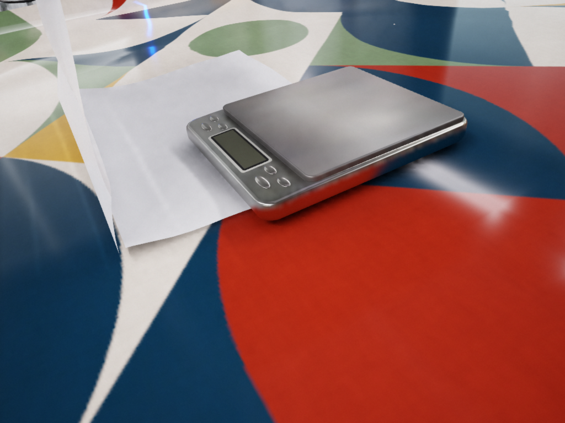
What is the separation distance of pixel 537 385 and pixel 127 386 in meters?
0.125

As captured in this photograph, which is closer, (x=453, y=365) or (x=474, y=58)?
(x=453, y=365)

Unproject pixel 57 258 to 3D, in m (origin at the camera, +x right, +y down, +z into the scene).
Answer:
(-0.101, 0.021, 0.190)

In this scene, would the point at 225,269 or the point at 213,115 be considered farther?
the point at 213,115

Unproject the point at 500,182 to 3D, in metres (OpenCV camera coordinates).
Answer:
(0.104, -0.014, 0.203)

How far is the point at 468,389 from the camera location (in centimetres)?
12.6

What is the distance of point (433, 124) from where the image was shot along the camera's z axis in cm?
21.6

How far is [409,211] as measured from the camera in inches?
7.58

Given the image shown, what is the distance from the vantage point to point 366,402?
4.94 inches

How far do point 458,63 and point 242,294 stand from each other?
26.4 centimetres

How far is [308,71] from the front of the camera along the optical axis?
34.2 cm

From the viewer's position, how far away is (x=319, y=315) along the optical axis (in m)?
0.152

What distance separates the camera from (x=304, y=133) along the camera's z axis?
222 mm

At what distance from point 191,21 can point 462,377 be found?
48.7 cm

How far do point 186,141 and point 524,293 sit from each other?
19.7cm

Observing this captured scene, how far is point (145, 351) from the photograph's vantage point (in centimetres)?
14.7
